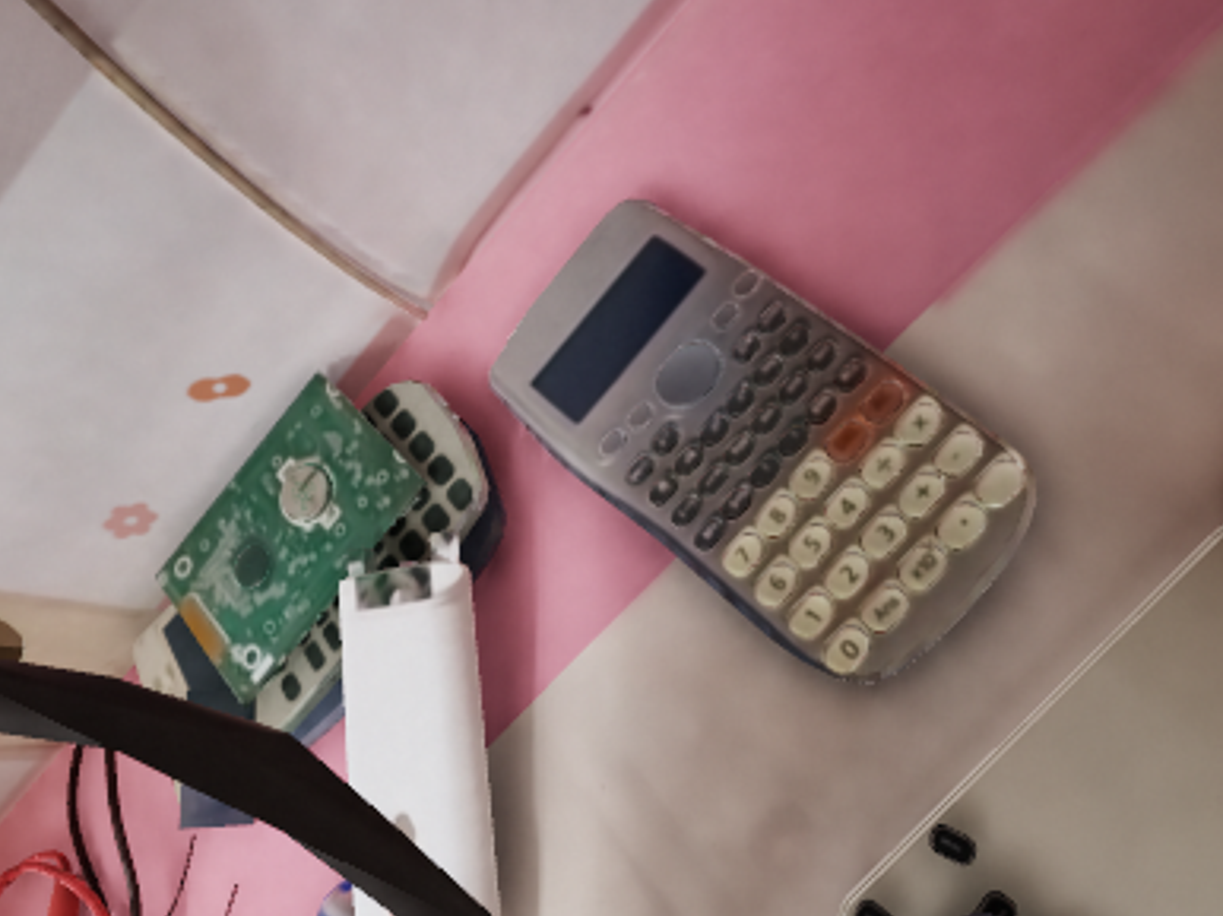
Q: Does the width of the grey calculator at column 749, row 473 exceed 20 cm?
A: no
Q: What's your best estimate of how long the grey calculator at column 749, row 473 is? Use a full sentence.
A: The object referred to as the grey calculator at column 749, row 473 is roughly 15.6 cm long.
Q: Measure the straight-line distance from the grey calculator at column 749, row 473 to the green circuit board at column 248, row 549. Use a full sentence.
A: The Euclidean distance from the grey calculator at column 749, row 473 to the green circuit board at column 248, row 549 measures 17.0 cm.
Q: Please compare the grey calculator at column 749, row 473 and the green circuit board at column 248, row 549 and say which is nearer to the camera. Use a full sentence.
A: In the depth comparison of the grey calculator at column 749, row 473 and the green circuit board at column 248, row 549, the closer one is the grey calculator.
